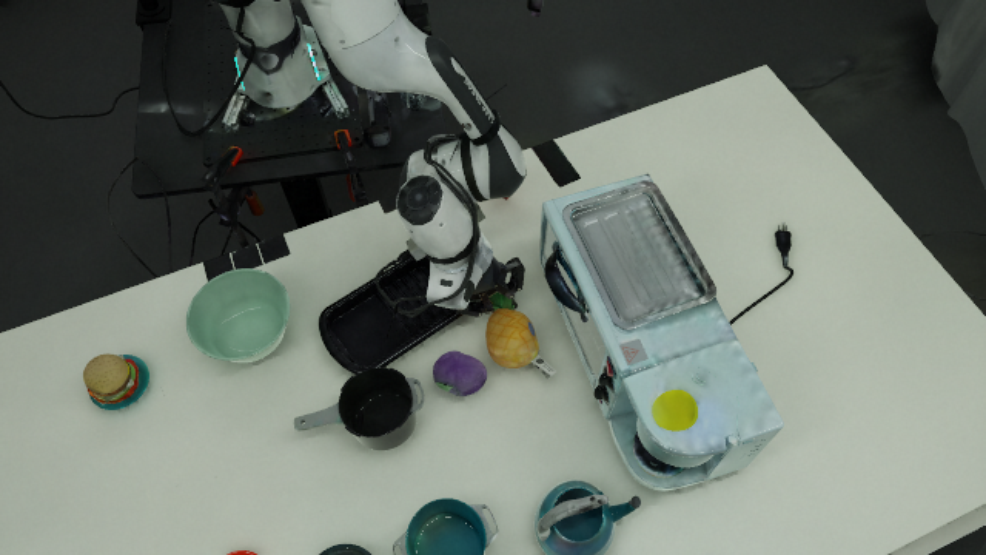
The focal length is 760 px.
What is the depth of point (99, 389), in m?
1.20
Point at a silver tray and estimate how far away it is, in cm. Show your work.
Pixel: (609, 236)
Edges: (591, 275), (684, 231)
Size in pixels = sqrt((684 - 591)^2 + (275 - 231)^2) = 103 px
Real size ≈ 16.1 cm
Distance = focal length * real size / size in pixels = 760 * 16.1 / 103 = 118.8 cm
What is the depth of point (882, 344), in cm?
129.6
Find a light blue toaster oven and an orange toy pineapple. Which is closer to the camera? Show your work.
Light blue toaster oven: at (687, 380), depth ≈ 104.1 cm
Orange toy pineapple: at (504, 349), depth ≈ 122.0 cm
Compare the depths: 104.1 < 122.0
Closer to the camera: light blue toaster oven
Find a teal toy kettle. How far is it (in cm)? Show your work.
Pixel: (572, 532)
Edges: (534, 517), (623, 517)
Size in pixels = 623 - 534 = 89 px
Real size ≈ 12.9 cm
Distance = focal length * real size / size in pixels = 760 * 12.9 / 89 = 110.2 cm
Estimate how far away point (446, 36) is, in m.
2.79
